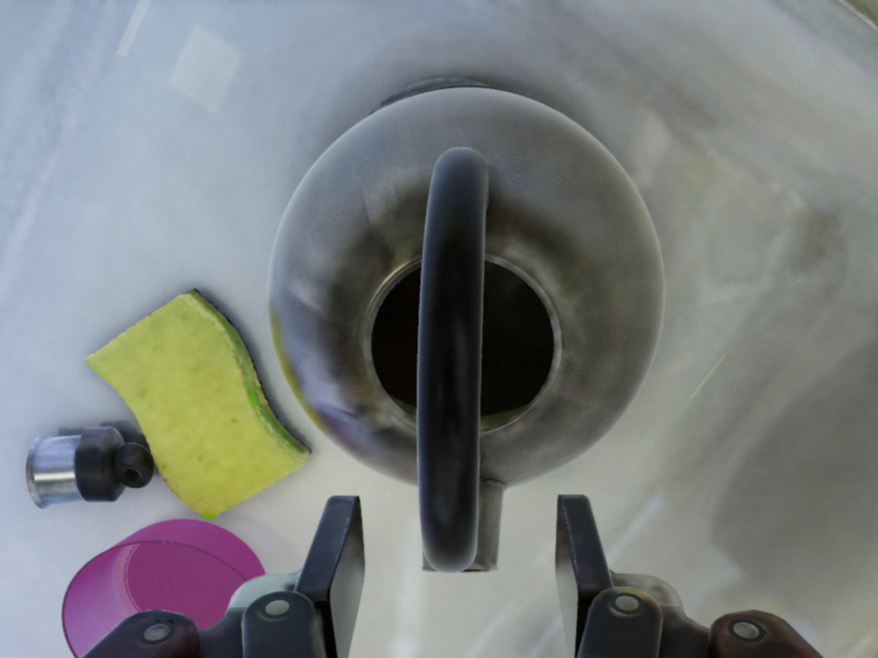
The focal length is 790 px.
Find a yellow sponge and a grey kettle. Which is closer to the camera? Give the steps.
Yellow sponge: at (175, 378), depth: about 43.2 cm
Grey kettle: at (519, 260), depth: about 30.1 cm
Depths: 30.1 < 43.2
Closer to the camera: grey kettle
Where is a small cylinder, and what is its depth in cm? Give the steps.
Pixel: (99, 478)
Endpoints: (86, 429), (93, 502)
Size in pixels = sqrt((93 - 86)^2 + (502 - 429)^2) = 73 px
Real size: about 4.1 cm
Depth = focal length * real size / size in pixels = 790 * 4.1 / 73 = 44.4 cm
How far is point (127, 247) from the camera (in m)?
0.429
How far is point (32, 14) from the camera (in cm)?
35.8
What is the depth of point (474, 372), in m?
0.212
